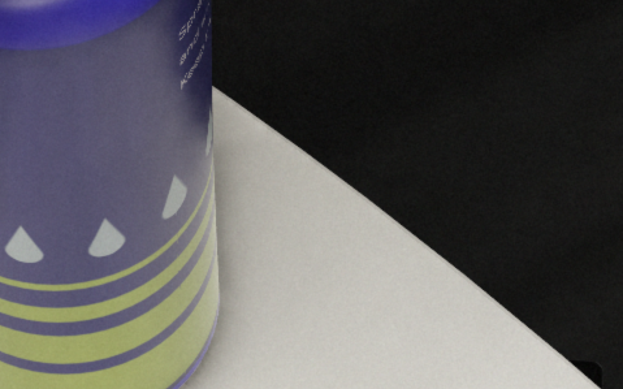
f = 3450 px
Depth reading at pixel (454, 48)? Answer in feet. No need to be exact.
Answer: 5 feet or so.
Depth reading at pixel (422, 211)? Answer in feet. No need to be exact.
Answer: 5 feet or so.
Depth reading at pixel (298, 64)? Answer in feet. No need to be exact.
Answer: 5 feet or so.
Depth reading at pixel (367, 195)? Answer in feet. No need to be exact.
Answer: 5 feet or so.
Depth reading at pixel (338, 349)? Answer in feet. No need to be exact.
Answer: 2 feet or so.
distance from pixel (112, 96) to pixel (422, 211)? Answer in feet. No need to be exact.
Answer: Estimated: 3 feet.
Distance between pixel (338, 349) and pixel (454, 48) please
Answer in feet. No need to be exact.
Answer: I'd say 3 feet.
